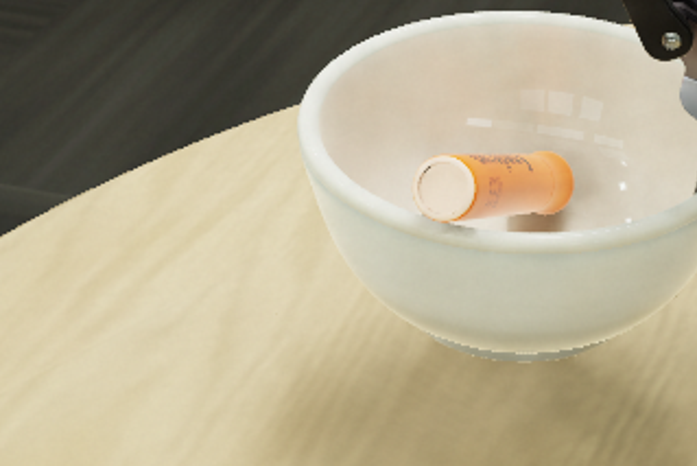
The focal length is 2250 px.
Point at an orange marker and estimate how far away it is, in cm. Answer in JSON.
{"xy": [462, 178], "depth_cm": 59.0}
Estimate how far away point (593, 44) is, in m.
0.70
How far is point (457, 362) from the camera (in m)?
0.71
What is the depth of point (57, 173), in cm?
217.9
